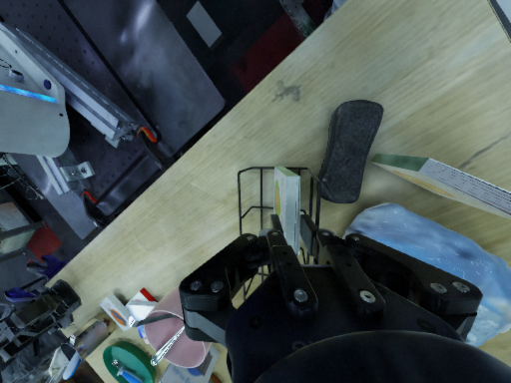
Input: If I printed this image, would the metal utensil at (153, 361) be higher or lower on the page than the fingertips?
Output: In the image, the metal utensil at (153, 361) appears lower than the fingertips.
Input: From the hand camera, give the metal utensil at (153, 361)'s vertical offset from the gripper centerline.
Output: Measured in the wrist cam image, the metal utensil at (153, 361)'s vertical distance from the end effector's aim line is 30.4 cm down.
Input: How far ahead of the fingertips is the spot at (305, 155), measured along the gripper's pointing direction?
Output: The forward offset of the spot at (305, 155) from the gripper's fingertips along the approach axis is 10.3 cm.
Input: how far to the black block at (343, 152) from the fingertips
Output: The gap from the gripper tips to the black block at (343, 152) is around 11.9 cm.
